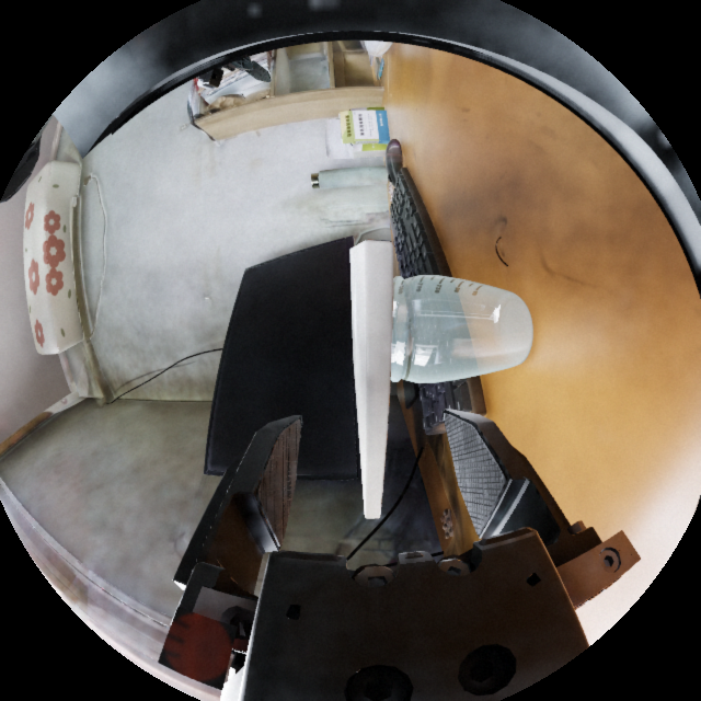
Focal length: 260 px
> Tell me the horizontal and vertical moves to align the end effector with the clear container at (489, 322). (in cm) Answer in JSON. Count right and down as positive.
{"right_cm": 6.6, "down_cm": -2.8}
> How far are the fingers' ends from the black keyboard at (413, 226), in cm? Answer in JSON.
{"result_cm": 32.8}
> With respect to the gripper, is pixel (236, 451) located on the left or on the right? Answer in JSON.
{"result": "left"}
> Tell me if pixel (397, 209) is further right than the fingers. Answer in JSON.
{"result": true}
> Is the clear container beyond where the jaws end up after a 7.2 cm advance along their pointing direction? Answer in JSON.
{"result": false}
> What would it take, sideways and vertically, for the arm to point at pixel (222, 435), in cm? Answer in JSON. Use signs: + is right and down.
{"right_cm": -25.0, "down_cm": 23.3}
